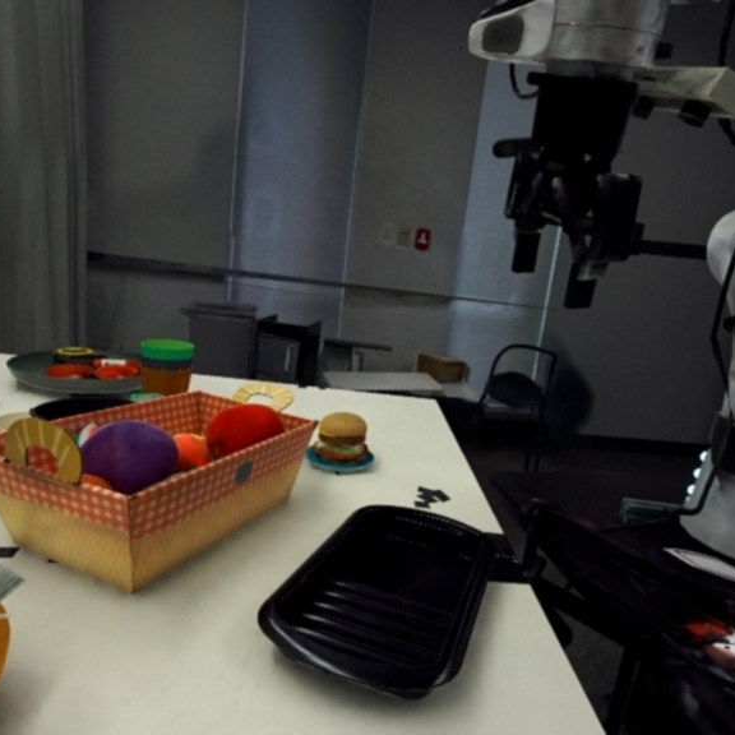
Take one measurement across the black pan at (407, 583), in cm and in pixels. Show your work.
Physical size ~ 15.0 cm
Opposite edges: (301, 565), (473, 625)
Size in pixels = sqrt((473 - 301)**2 + (625 - 565)**2) = 182 px
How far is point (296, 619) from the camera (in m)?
0.44
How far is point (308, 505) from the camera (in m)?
0.64
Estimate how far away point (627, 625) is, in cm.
52.9
